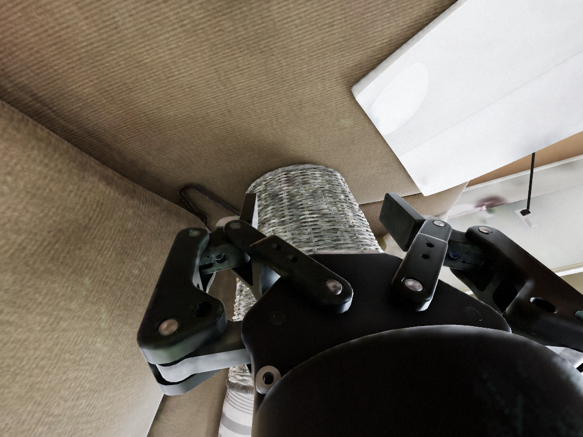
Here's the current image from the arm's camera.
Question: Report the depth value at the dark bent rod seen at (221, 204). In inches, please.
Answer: 16.0 inches

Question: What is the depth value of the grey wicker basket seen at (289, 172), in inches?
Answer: 13.8 inches

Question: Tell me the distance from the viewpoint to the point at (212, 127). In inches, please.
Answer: 11.0 inches

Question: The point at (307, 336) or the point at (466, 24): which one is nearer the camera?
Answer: The point at (307, 336)

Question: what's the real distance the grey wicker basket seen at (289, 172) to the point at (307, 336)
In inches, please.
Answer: 11.9 inches

